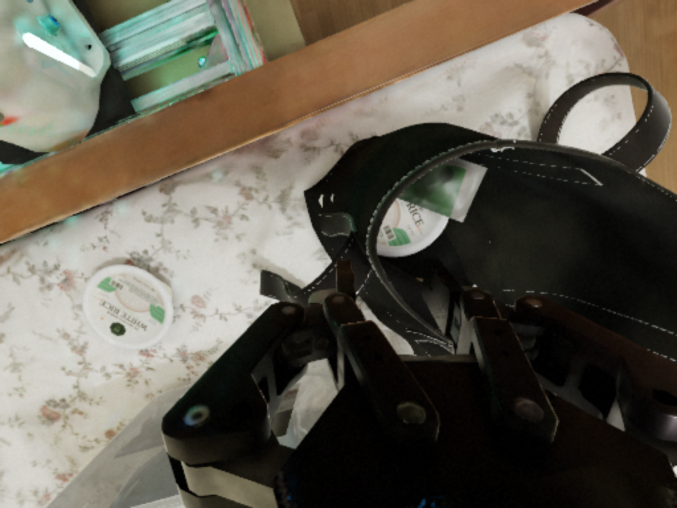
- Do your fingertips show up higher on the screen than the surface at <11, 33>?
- No.
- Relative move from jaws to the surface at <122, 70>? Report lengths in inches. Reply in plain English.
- Estimate: 11 inches left, 5 inches up and 12 inches forward.
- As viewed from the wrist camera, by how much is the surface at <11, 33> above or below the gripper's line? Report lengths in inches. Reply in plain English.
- 6 inches up.
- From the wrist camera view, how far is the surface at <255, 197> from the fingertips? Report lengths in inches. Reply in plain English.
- I estimate 14 inches.
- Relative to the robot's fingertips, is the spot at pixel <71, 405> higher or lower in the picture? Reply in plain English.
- In the picture, the spot at pixel <71, 405> appears lower than the robot's fingertips.
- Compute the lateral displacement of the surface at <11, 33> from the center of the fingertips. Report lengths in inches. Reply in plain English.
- About 12 inches left.
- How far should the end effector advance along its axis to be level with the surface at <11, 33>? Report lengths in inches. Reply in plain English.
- Around 7 inches to go.
